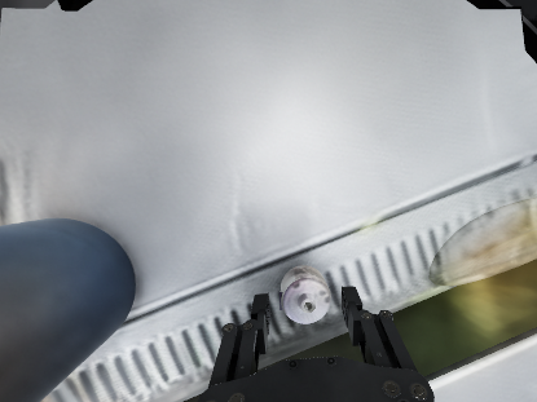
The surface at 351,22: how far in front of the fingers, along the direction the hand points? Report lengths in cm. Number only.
7.3
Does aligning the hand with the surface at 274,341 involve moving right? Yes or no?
no
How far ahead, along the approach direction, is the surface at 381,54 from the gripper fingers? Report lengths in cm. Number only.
6.8
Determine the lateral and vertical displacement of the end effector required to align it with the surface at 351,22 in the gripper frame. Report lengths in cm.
3.5 right, 16.7 up
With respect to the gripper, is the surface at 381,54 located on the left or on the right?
right
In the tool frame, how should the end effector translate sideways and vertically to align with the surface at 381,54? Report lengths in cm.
5.6 right, 14.7 up
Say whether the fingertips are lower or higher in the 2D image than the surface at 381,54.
lower
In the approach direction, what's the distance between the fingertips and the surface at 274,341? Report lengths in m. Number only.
0.010
